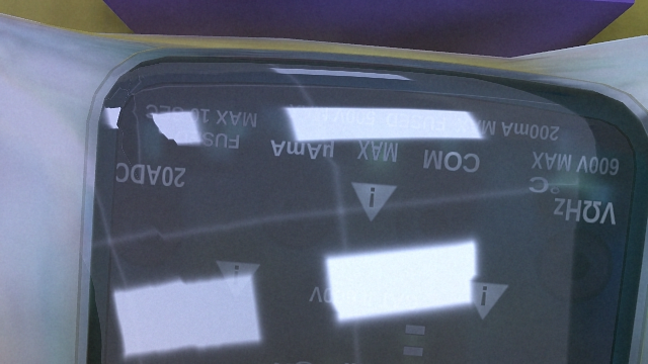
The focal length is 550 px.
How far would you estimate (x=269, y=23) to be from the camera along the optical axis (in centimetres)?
17.9

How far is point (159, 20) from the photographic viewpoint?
0.183 metres

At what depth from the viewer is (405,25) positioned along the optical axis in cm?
17.2

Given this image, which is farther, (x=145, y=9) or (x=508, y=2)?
(x=145, y=9)

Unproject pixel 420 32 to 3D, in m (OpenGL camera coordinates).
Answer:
(0.031, 0.048, -0.177)

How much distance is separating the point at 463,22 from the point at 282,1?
0.055 m

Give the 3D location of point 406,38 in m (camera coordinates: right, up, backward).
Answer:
(0.028, 0.048, -0.182)

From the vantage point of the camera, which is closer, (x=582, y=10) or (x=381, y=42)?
(x=582, y=10)

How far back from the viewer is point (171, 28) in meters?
0.189

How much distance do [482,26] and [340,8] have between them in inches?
1.75

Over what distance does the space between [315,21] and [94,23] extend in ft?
0.279

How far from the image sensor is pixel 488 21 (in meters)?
0.165

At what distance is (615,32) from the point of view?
0.199 metres

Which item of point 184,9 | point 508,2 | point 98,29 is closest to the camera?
point 508,2

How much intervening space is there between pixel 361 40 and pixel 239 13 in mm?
42

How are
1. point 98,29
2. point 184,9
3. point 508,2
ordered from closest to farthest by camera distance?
point 508,2, point 184,9, point 98,29

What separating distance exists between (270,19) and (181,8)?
0.092ft

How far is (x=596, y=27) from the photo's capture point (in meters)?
0.164

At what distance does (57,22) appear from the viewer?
0.655 feet

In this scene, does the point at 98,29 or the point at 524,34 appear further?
the point at 98,29

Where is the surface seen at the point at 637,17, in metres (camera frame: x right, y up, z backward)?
(0.115, 0.060, -0.200)

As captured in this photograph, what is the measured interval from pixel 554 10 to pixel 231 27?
10.1cm

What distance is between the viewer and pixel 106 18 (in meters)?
0.200
